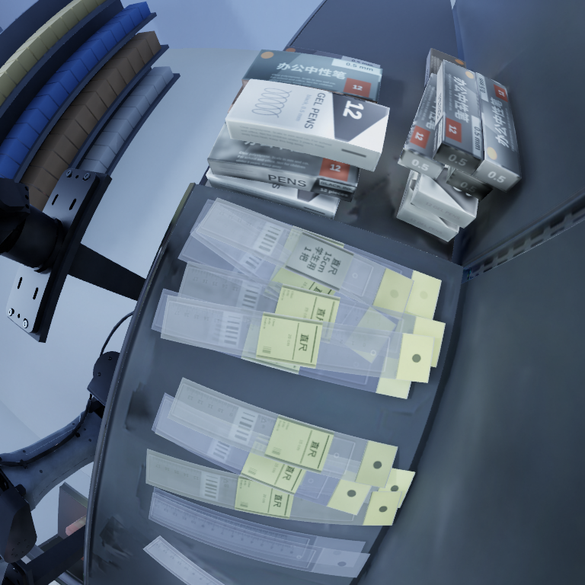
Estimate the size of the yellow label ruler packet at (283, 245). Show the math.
True span ~ 20.8 cm
Edges: (207, 212), (408, 299)
Apparent span = sqrt((408 - 207)**2 + (299 - 212)**2) = 219 px
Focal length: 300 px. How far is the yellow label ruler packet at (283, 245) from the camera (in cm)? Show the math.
Distance from the camera = focal length * true span / apparent span = 300 * 20.8 / 219 = 28.5 cm
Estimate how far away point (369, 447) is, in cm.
23.5
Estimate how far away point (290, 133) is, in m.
0.232
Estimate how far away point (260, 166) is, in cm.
25.6
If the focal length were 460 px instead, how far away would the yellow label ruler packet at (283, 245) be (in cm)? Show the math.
Distance from the camera = focal length * true span / apparent span = 460 * 20.8 / 219 = 43.7 cm
